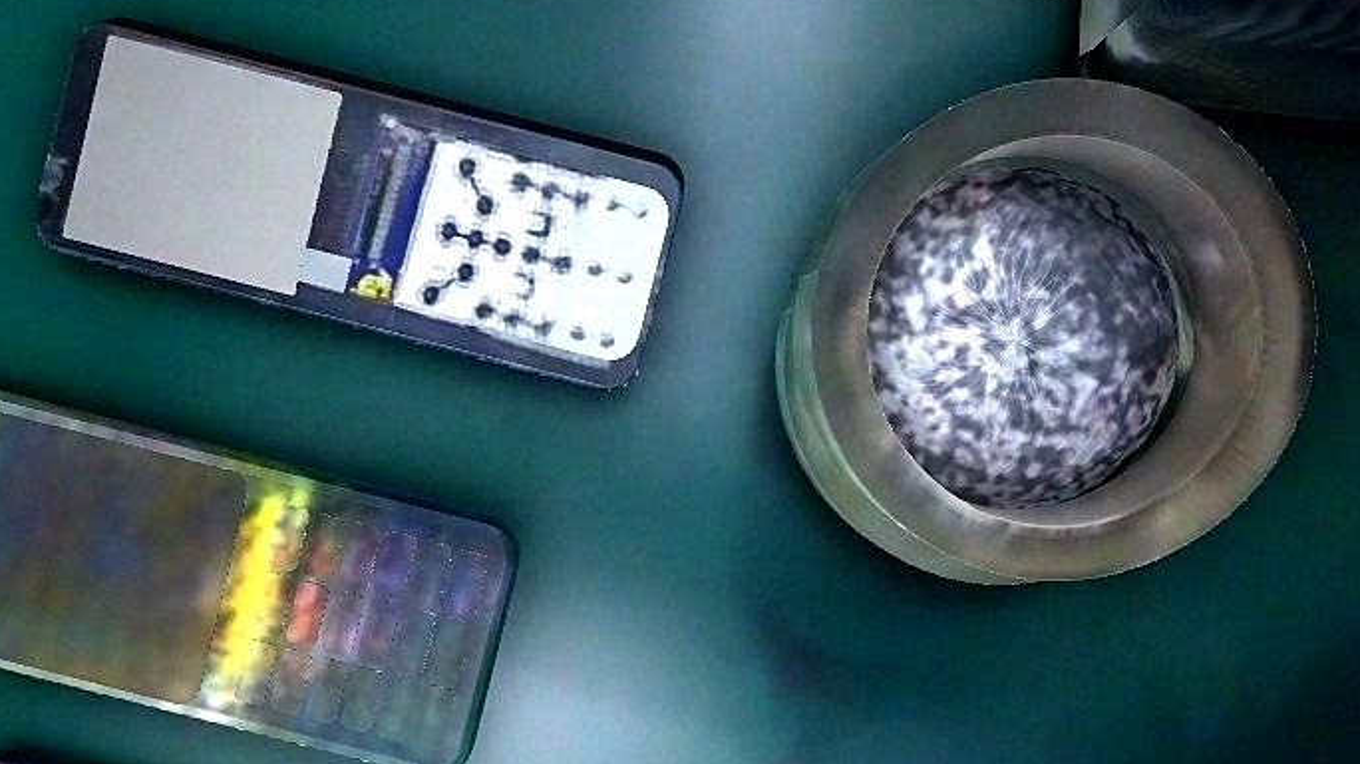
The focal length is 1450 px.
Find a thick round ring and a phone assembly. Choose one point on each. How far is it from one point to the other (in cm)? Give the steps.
Thick round ring: pixel (1213, 460), depth: about 26.2 cm
Phone assembly: pixel (352, 231), depth: about 30.0 cm
Difference across the image: about 16.8 cm
Depth difference = 30.0 - 26.2 = 3.8 cm
Total distance = sqrt(difference across the image^2 + depth difference^2) = sqrt(16.8^2 + 3.8^2) = 17.2 cm
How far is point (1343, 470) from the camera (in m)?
0.307
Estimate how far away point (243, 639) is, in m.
0.301
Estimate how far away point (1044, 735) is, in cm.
31.2
